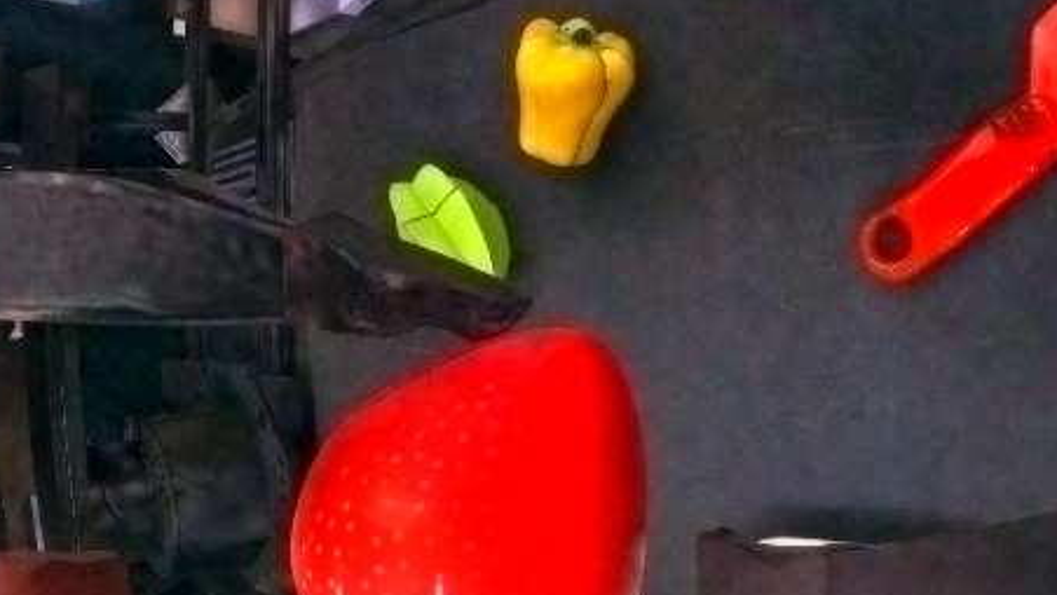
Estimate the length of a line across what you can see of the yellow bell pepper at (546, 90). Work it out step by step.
True size ≈ 3.4 cm
Opposite edges: (518, 82), (599, 105)
Size in the image = √((599 - 518)² + (105 - 82)²) = 84 px
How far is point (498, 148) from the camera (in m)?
0.366
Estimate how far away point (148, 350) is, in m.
0.727
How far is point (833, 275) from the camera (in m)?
0.234
